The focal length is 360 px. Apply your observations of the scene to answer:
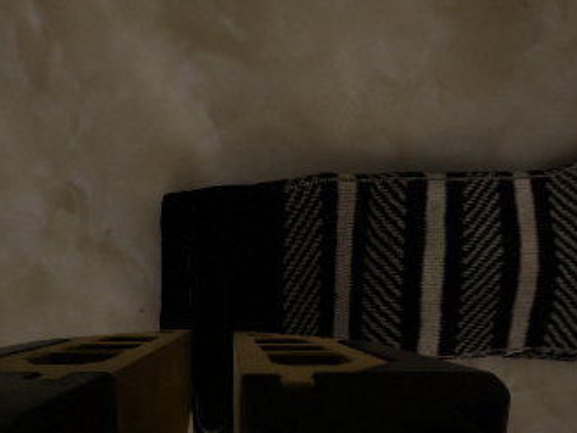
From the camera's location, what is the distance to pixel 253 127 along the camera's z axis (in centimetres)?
16.0

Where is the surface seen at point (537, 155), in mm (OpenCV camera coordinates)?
(108, -27, 179)

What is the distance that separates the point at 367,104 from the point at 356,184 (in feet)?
0.148

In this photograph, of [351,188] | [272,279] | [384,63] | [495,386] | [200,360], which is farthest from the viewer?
[384,63]

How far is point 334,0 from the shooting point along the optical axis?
0.158 meters

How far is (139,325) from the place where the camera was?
166 mm

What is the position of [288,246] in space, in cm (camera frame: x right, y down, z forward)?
(-0.1, 1.0, 12.0)

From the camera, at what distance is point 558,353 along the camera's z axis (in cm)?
19.1

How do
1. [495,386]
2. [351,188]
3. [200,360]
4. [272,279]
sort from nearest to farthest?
[495,386] → [200,360] → [272,279] → [351,188]

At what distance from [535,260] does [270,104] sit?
5.35 inches

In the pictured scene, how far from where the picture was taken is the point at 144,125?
15.4 centimetres

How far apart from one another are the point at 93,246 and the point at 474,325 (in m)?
0.177

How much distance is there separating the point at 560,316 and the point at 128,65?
0.736ft

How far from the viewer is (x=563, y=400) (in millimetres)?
200

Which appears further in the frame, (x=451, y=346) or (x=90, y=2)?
(x=451, y=346)

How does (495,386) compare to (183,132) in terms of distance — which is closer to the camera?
(495,386)

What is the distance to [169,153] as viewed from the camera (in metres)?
0.157

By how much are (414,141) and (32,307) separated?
196mm

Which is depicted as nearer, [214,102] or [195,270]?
[195,270]

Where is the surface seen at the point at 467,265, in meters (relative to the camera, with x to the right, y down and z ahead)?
(0.075, 0.021, 0.168)

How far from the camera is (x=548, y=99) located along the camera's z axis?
0.176m

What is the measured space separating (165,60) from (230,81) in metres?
0.030

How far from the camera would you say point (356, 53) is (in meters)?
0.162
